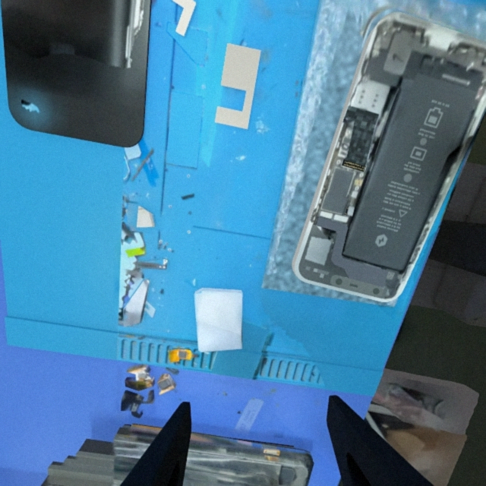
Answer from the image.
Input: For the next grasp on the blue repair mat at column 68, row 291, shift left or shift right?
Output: left
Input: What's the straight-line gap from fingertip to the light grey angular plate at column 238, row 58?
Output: ~16.7 centimetres
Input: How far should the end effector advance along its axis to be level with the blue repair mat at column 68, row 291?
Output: ~6.5 centimetres
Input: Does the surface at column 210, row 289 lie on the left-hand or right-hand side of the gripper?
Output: left
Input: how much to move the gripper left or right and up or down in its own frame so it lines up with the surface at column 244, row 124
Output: left by 0.5 centimetres, up by 12.4 centimetres
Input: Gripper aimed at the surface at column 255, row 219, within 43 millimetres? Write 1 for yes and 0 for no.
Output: 0
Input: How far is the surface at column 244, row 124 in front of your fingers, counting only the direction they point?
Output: ~6.2 centimetres
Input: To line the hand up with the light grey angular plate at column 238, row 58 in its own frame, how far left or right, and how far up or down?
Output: left by 0.9 centimetres, up by 15.5 centimetres
